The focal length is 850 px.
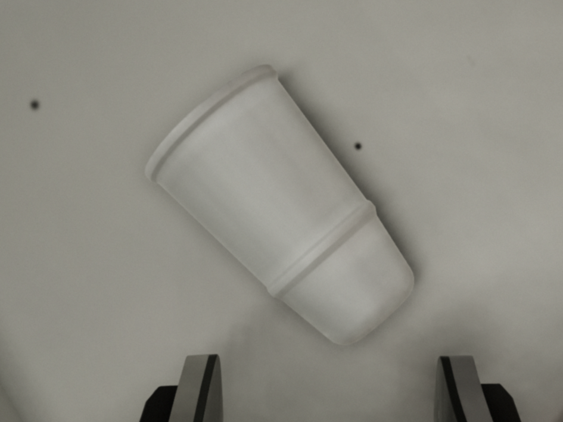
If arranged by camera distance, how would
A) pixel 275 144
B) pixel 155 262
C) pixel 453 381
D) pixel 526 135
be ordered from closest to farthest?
pixel 453 381 < pixel 275 144 < pixel 526 135 < pixel 155 262

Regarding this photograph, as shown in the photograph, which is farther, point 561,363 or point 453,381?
point 561,363

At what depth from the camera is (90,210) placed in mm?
268

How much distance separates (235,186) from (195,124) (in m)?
0.018

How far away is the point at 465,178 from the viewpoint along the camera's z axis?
0.240 m

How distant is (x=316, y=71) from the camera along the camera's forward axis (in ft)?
0.823

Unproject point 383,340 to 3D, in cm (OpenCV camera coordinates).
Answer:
(3.0, 3.8, 24.5)

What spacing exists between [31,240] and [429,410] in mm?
135

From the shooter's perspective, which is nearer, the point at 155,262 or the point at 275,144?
the point at 275,144

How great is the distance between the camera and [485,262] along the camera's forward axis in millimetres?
238

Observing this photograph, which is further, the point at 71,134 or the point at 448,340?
the point at 71,134

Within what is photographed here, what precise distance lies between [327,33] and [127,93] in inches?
2.55

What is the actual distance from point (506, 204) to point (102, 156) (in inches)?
4.87

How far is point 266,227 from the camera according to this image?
214 millimetres

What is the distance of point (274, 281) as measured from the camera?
22.0cm

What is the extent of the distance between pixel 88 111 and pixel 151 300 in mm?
62

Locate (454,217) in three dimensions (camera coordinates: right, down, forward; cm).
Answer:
(5.0, 0.2, 24.1)

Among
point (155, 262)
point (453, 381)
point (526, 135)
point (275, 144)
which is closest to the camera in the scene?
point (453, 381)

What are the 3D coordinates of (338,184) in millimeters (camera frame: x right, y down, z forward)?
(15, -7, 219)

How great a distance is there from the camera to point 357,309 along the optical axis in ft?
0.705

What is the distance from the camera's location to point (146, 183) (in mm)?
263

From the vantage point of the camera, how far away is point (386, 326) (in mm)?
245
